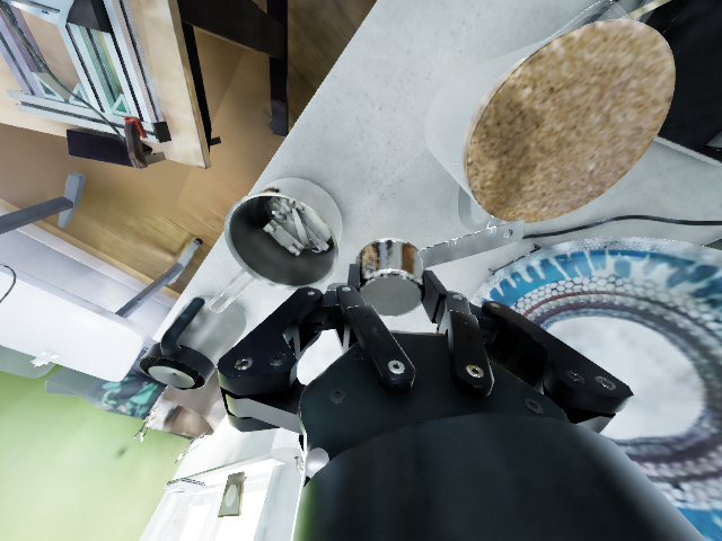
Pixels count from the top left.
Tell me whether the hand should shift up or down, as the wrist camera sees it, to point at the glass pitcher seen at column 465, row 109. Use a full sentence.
Go up to aim at the glass pitcher seen at column 465, row 109.
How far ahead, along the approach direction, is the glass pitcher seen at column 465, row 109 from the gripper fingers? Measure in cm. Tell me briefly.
Estimated 5.4 centimetres.
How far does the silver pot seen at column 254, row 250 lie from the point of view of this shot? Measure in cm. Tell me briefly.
Looks like 39.7 centimetres.
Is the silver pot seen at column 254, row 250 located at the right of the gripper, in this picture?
no
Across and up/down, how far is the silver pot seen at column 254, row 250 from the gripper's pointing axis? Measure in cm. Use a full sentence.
The gripper should go 20.7 centimetres to the left and 5.7 centimetres down.
